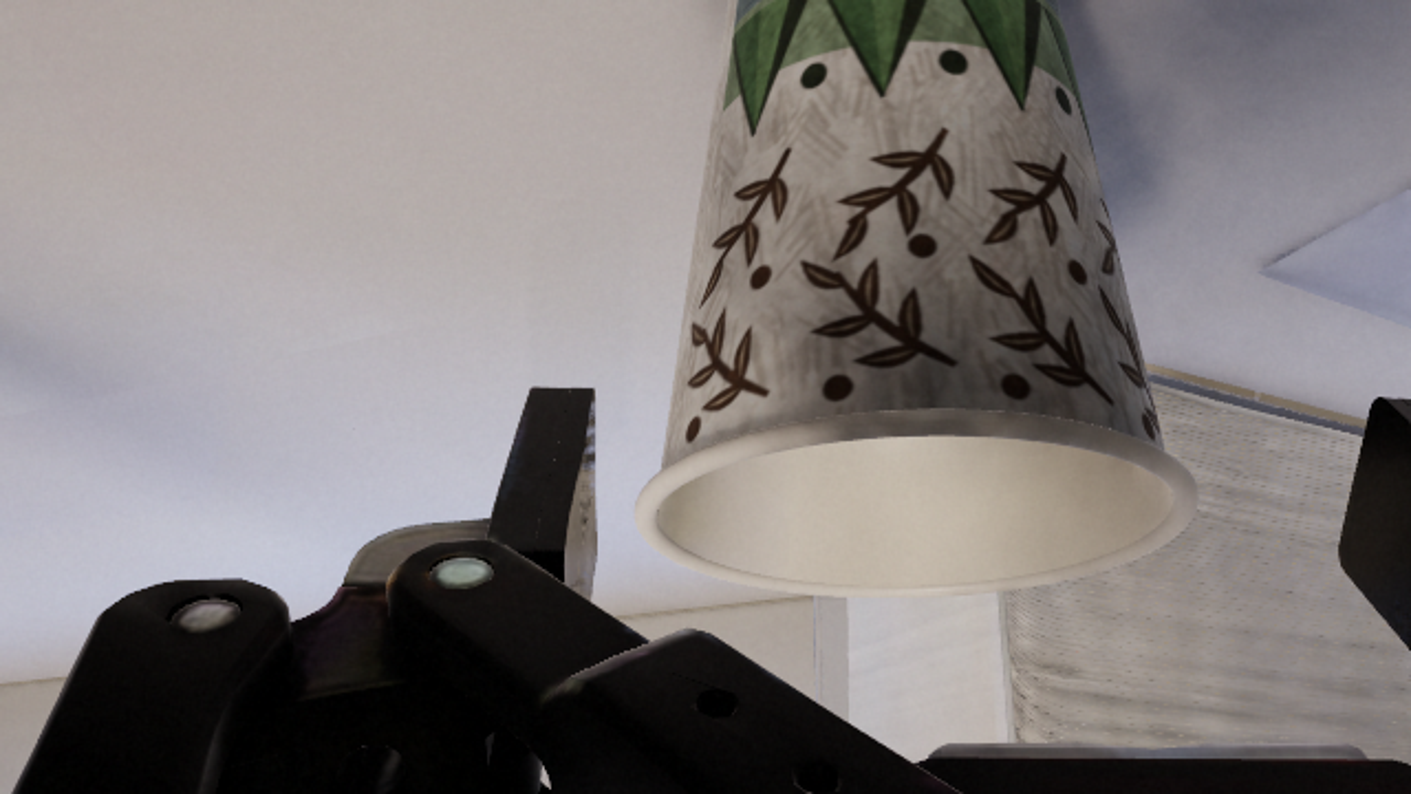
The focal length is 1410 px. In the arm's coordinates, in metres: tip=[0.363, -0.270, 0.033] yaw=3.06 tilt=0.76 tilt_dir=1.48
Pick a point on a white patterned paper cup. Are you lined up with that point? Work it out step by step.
White patterned paper cup: pixel (922, 179)
Where the gripper would land, going straight down: above the picture
Offset right in the picture ≈ 0.003 m
Offset up in the picture ≈ -0.024 m
Picture right, in the arm's axes = (cos(yaw), sin(yaw)) = (cos(3.06), sin(3.06)) = (-0.997, 0.082)
Picture up, in the arm's axes = (-sin(yaw), cos(yaw)) = (-0.082, -0.997)
Move = offset right × picture right + offset up × picture up = 0.003 × (-0.997, 0.082) + (-0.024) × (-0.082, -0.997) = (-0.001, 0.024) m
Target = tip + move = (0.363, -0.270) + (-0.001, 0.024) = (0.362, -0.246) m
Distance to move = √((-0.001)² + 0.024²) = 0.024 m
Lined up (within 0.02 m)? 0.024 ≥ 0.02, so no
